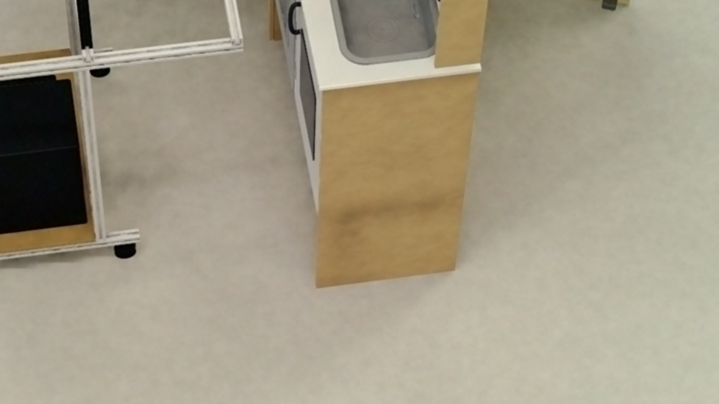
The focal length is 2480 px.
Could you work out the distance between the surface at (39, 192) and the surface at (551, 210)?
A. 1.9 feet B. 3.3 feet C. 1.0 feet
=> B.
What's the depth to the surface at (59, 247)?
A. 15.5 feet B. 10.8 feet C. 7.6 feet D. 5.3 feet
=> A.
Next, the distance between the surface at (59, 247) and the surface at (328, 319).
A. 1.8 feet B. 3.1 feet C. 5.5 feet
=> A.
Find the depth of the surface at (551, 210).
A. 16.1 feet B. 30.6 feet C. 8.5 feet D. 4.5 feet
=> A.
